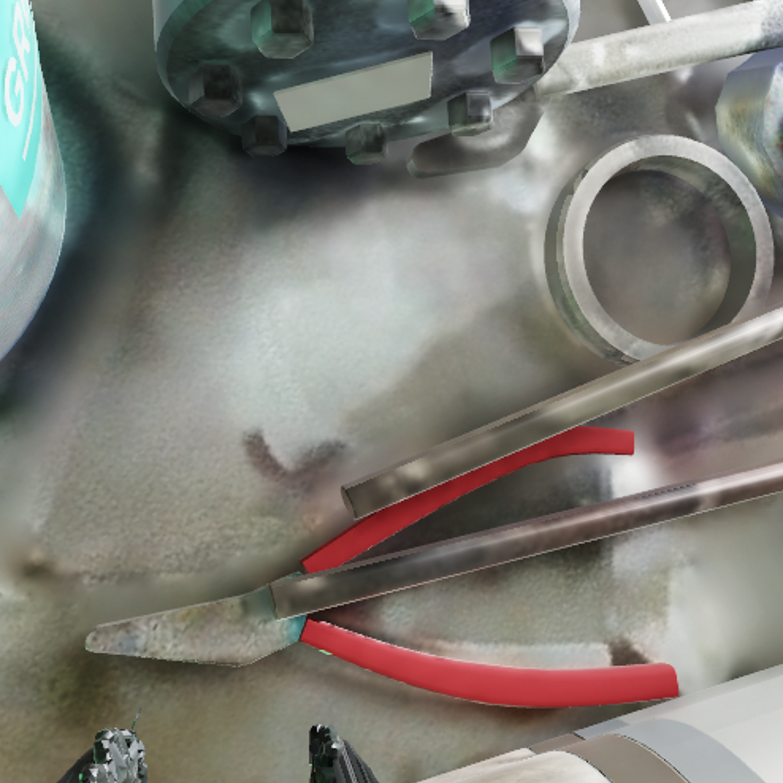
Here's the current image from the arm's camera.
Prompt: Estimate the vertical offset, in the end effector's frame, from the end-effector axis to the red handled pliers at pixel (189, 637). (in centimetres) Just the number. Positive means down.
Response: 3.5

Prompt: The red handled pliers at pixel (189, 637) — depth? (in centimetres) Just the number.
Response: 17.1

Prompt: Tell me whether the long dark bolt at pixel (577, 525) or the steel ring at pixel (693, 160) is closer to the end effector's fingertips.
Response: long dark bolt

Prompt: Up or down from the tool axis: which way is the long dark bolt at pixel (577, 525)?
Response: down

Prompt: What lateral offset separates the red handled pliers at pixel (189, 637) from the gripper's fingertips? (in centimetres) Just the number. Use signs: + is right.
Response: -1.3

